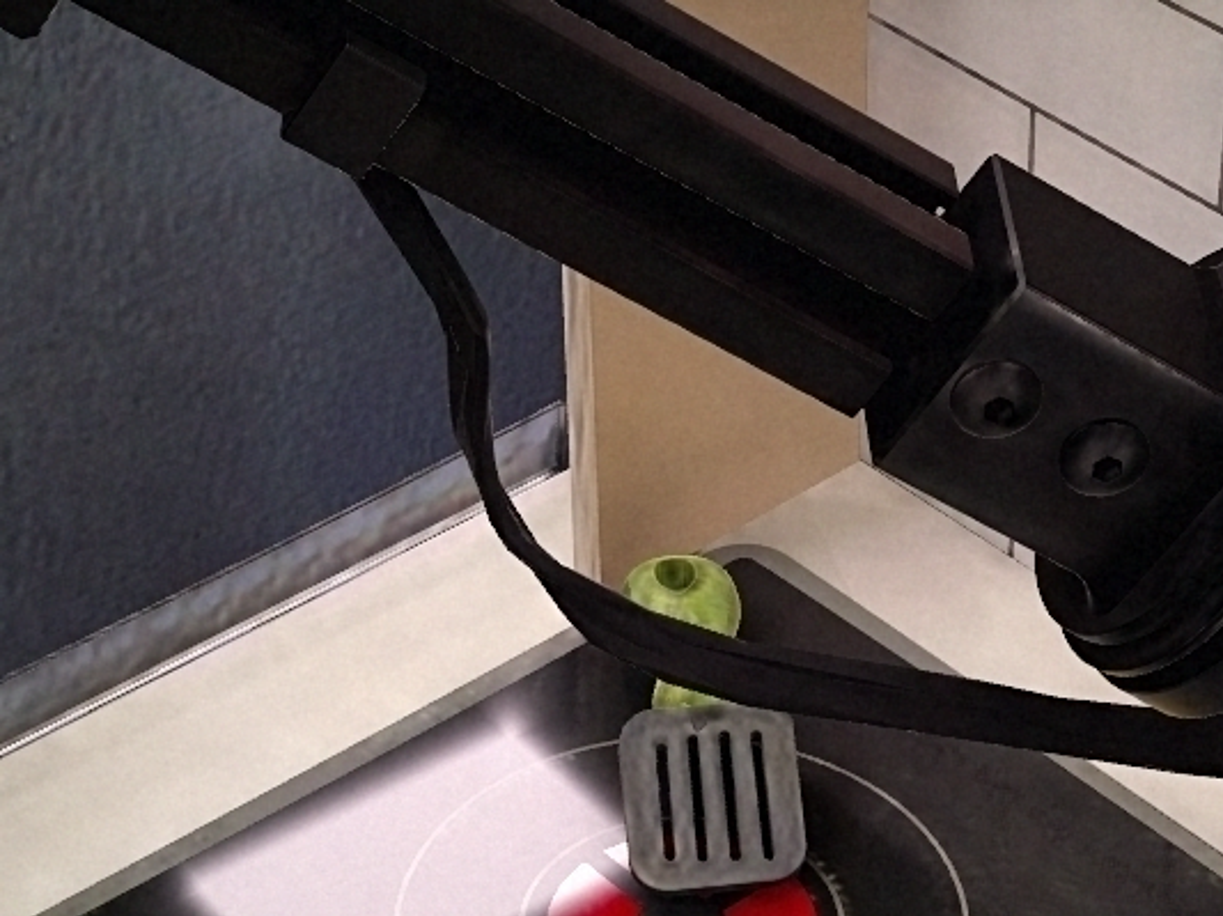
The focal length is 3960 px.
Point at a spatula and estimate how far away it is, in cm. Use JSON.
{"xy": [707, 715], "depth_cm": 75.7}
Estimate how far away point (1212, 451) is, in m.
0.375
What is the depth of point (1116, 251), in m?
0.383
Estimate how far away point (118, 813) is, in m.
0.772
